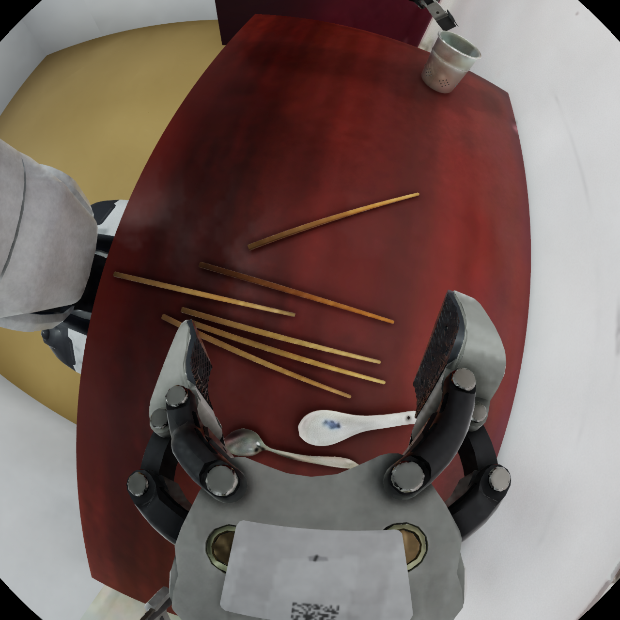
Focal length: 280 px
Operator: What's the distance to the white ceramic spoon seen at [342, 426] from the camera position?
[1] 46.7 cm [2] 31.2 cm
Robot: 2
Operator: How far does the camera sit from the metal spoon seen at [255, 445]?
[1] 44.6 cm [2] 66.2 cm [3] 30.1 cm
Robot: 3
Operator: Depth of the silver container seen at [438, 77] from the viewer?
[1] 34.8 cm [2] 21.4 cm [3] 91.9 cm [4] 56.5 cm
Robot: 1
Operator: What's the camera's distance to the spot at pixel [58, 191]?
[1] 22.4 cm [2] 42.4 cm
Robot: 1
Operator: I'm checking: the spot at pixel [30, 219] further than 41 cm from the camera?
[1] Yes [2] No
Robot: 2
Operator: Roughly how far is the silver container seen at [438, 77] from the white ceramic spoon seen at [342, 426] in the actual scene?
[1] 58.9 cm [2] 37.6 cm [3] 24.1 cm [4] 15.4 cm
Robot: 1
